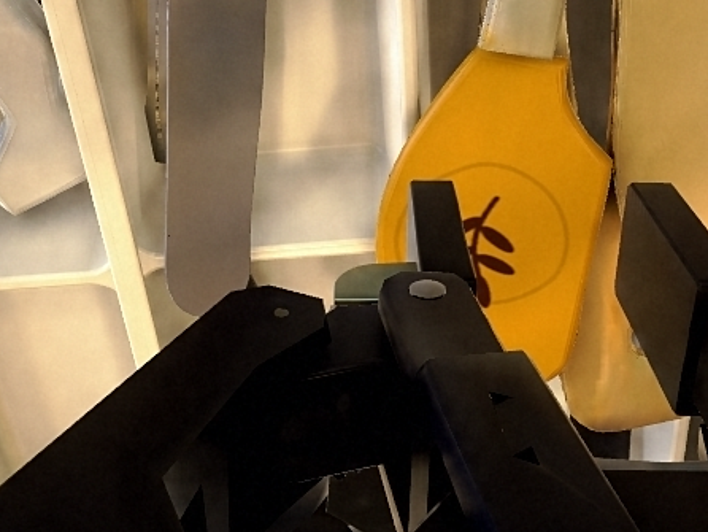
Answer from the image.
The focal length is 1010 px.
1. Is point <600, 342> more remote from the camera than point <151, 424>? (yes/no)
Yes.
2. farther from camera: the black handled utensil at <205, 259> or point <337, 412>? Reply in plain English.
The farther one is the black handled utensil at <205, 259>.
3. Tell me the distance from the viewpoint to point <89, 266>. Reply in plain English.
It's about 32.5 centimeters away.
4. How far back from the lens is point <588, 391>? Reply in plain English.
About 33.4 centimeters.
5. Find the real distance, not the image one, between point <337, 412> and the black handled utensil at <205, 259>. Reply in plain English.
Best guess: 19.4 centimeters.
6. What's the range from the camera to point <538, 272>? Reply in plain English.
Somewhere near 30.4 centimeters.
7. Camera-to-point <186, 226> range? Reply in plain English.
Close to 30.3 centimeters.
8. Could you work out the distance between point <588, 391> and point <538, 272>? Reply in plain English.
Straight line: 5.4 centimeters.
